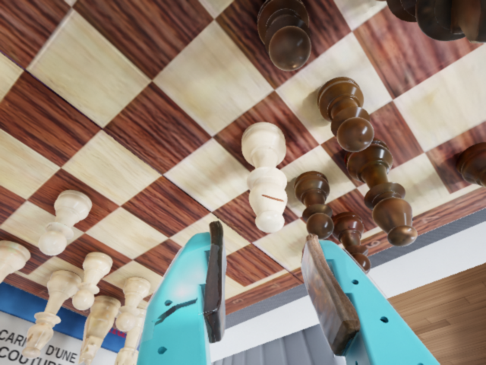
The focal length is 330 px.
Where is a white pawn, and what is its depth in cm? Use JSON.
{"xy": [100, 265], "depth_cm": 17.4}
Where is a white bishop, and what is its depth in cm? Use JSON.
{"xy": [268, 146], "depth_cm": 11.6}
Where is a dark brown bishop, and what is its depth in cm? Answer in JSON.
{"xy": [393, 214], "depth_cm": 10.2}
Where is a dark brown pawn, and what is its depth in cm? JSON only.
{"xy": [351, 125], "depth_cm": 9.4}
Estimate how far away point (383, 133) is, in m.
0.13
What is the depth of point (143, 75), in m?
0.11
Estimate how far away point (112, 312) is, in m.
0.20
